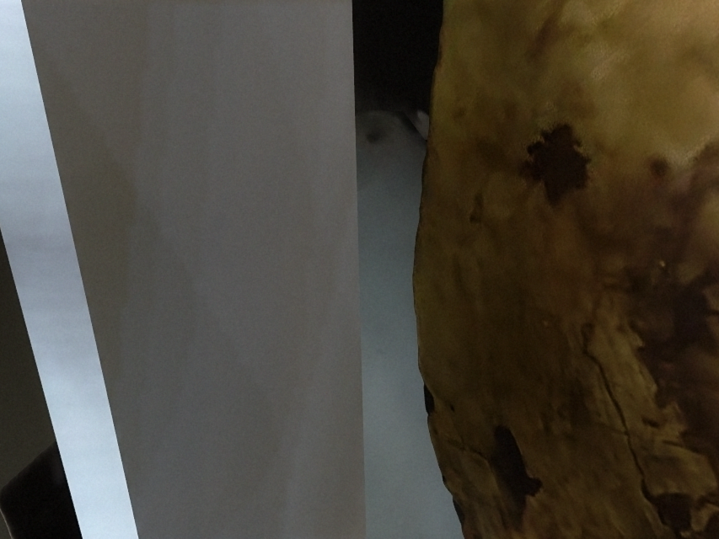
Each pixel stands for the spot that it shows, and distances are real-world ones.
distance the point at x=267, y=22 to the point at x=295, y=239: 12 mm
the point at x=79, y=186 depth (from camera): 25 mm
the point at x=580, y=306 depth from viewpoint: 393 mm
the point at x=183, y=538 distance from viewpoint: 35 mm
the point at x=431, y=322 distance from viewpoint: 551 mm
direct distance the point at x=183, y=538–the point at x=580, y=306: 379 mm
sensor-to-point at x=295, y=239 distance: 43 mm
